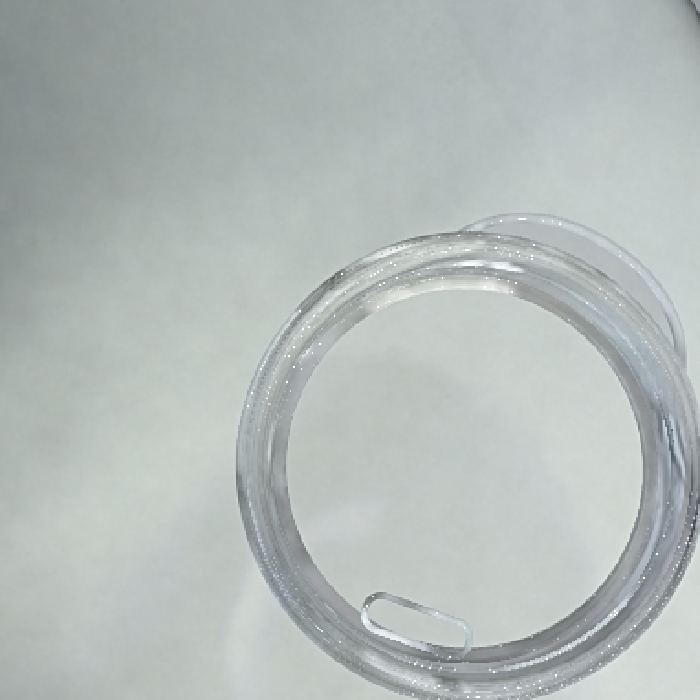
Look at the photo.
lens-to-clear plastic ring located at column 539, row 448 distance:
184 mm
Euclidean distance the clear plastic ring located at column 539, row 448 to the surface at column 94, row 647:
89 mm
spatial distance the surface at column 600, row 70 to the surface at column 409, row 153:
41 mm
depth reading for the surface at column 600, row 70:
206 mm
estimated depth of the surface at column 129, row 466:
192 mm
